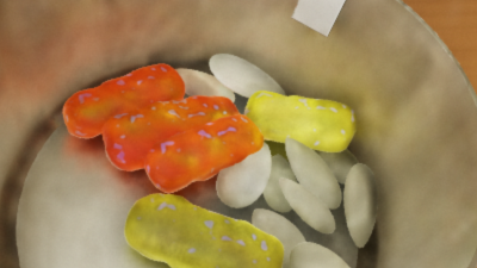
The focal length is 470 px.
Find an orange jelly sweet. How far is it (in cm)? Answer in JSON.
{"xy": [132, 139], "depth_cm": 10.3}
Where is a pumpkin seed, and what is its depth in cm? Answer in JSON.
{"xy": [330, 193], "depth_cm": 10.3}
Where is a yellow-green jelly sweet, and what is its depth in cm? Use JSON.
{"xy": [160, 224], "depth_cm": 9.1}
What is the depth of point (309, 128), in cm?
10.6
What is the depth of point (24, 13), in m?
0.091
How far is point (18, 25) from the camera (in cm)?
9.1
